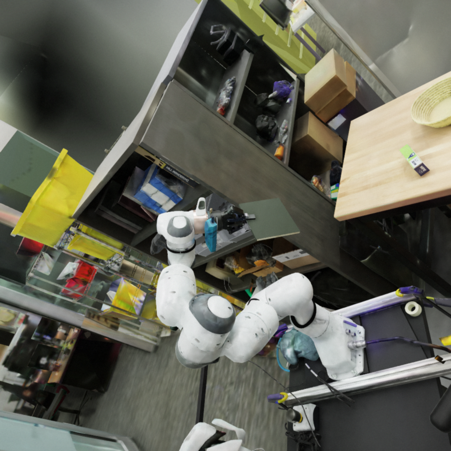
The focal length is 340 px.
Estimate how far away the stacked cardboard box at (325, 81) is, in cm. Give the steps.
Physical span ~ 35.5 cm
Edges: (304, 102), (344, 63)
Span in pixels = sqrt((344 - 304)**2 + (102 - 63)**2) = 56 px
Distance from the camera = focal length * physical span / span in pixels = 340 * 35.5 / 56 = 215.5 cm
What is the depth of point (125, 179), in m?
2.104
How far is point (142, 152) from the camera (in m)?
1.464
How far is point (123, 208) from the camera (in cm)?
180.2
